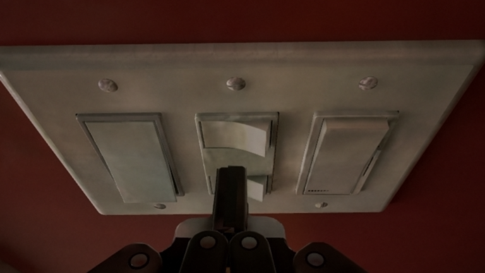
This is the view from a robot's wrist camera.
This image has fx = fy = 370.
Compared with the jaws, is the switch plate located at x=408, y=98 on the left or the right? Right, that's it.
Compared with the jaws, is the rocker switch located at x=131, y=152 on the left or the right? Left, that's it.
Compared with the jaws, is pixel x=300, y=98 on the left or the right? Right, that's it.
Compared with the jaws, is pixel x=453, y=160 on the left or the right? Right, that's it.
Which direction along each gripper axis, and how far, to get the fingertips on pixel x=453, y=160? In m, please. Go 0.109 m to the right, 0.010 m down and 0.032 m forward.
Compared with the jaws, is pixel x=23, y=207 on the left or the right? Left, that's it.
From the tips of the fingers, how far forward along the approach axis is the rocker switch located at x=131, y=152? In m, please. I'd say 0.014 m.
